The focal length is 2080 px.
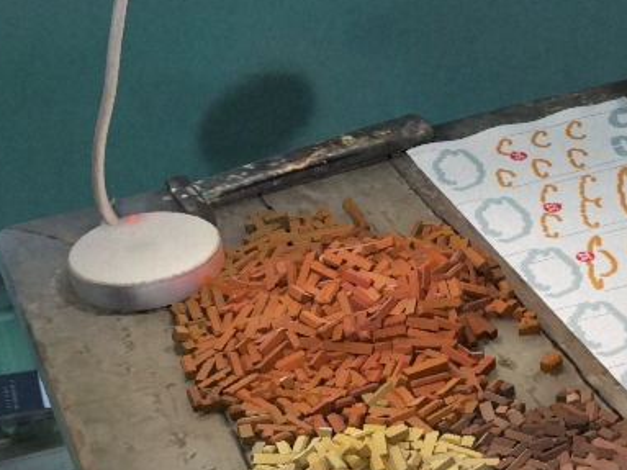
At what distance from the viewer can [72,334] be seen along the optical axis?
1260 millimetres

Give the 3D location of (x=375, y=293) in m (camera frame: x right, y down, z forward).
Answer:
(0.036, 0.035, 1.219)

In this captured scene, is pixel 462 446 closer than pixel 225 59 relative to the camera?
Yes

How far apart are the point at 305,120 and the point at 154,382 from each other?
81.0cm

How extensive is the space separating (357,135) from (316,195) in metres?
0.07

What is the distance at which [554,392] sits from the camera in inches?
44.91

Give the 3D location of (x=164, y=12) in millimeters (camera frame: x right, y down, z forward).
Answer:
(-135, -202, 1896)

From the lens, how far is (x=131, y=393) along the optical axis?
119.0 cm

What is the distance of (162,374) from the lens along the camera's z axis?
3.957 ft

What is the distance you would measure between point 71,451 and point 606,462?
0.985 feet

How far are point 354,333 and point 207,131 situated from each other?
797 mm

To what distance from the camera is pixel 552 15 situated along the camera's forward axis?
79.25 inches

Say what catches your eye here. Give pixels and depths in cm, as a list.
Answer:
- printed pattern sheet (532, 190): 136.0 cm
- desk lamp (161, 269): 127.6 cm

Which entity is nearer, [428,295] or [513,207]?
[428,295]

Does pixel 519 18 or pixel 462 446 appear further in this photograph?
pixel 519 18

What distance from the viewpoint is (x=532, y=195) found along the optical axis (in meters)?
1.35

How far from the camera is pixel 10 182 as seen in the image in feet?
6.31

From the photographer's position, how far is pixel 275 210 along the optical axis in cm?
138.1
